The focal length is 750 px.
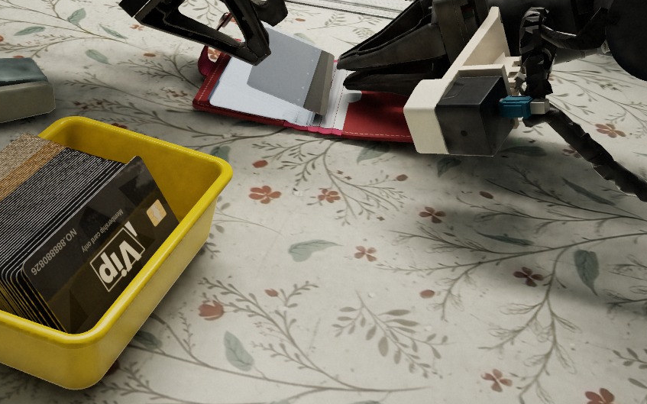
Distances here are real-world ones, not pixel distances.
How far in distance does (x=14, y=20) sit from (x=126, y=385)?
35.4 cm

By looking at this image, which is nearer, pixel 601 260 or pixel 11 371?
pixel 11 371

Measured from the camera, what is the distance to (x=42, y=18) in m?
0.553

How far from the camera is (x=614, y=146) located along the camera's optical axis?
0.507 meters

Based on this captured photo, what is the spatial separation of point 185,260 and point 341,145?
154 mm

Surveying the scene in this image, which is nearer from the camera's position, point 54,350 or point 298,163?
point 54,350

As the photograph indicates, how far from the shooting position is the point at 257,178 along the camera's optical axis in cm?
42.6

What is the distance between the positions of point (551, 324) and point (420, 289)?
6.4 cm

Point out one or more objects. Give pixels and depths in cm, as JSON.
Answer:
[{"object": "yellow tray", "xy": [192, 172], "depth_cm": 36.7}]

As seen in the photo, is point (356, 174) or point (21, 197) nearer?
point (21, 197)

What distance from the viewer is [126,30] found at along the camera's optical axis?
556mm

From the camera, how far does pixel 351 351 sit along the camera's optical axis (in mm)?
331

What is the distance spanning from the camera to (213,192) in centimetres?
34.1

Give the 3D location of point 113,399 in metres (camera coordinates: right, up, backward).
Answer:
(-0.083, -0.078, -0.294)

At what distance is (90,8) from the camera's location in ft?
1.894

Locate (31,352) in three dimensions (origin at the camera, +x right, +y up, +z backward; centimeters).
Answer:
(-11.0, -5.7, -28.0)

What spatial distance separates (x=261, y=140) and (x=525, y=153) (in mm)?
170

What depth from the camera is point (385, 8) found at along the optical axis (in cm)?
65.8
